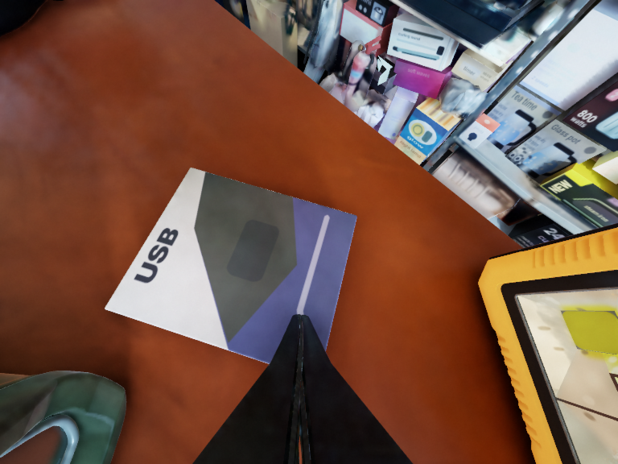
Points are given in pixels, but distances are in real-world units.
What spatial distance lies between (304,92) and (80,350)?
27.5 centimetres

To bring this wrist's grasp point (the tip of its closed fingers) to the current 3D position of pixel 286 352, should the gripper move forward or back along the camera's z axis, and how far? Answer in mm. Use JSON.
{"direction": "back", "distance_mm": 29}

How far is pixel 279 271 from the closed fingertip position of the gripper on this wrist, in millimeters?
34

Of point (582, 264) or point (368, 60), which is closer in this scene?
point (582, 264)

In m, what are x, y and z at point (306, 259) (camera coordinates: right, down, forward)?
(-0.002, 0.016, 0.120)

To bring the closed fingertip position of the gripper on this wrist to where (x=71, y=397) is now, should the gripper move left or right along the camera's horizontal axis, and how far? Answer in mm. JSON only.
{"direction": "left", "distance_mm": 105}

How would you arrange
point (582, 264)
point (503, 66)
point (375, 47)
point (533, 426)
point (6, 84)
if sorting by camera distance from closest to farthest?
point (582, 264)
point (533, 426)
point (6, 84)
point (503, 66)
point (375, 47)

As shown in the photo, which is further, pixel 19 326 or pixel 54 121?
pixel 54 121

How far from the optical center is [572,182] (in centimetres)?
84.9

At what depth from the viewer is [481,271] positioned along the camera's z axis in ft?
0.53

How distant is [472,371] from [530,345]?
0.04 metres

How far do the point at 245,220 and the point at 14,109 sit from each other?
0.864 feet

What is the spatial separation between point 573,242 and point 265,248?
15.3 cm

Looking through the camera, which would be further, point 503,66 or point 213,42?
point 503,66

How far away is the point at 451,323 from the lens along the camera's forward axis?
0.15 m

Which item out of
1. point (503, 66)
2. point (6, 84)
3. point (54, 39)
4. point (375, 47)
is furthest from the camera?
point (375, 47)

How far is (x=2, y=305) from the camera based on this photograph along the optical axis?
136 mm

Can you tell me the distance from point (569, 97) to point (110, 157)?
132.6 centimetres

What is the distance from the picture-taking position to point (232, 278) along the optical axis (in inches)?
4.50

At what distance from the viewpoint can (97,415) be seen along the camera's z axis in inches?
4.14

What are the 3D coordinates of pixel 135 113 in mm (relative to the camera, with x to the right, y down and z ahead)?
(-164, -112, 197)

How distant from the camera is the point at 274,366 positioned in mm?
56

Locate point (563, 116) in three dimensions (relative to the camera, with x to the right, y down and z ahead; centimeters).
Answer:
(99.7, -45.2, 81.5)

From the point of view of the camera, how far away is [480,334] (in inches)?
5.73

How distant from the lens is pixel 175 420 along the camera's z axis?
0.395ft

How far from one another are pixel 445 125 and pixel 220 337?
3.980 ft

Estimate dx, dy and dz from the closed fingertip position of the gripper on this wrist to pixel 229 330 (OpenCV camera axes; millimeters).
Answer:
(-36, 8, 13)
